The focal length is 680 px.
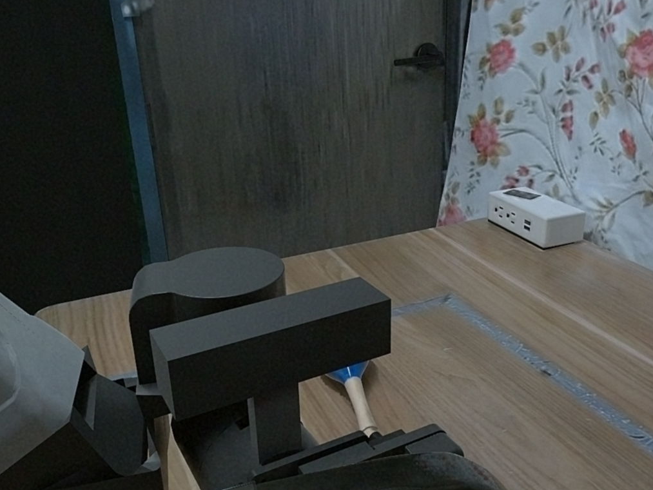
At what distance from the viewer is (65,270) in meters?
1.998

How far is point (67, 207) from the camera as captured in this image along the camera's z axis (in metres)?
1.939

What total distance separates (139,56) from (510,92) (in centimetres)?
122.6

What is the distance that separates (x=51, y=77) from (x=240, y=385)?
1.774 m

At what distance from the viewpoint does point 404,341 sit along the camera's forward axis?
73.8 cm

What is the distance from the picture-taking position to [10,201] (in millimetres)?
1881

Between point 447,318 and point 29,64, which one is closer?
point 447,318

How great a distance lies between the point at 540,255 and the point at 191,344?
76.9 cm

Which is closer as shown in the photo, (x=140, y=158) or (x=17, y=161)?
(x=17, y=161)

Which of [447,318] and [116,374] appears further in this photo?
[447,318]

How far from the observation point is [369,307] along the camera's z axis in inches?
10.54

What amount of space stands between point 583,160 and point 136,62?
1356 millimetres

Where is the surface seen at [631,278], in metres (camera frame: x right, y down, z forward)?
(0.386, 0.042, 0.852)

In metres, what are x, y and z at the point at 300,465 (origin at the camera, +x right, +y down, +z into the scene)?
(-0.010, 0.083, 0.257)

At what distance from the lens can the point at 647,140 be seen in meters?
0.847

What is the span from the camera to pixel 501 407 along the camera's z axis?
2.029 ft

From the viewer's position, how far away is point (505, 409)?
2.022 ft

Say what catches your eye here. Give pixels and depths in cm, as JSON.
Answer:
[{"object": "white box", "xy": [540, 222], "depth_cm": 94.1}]
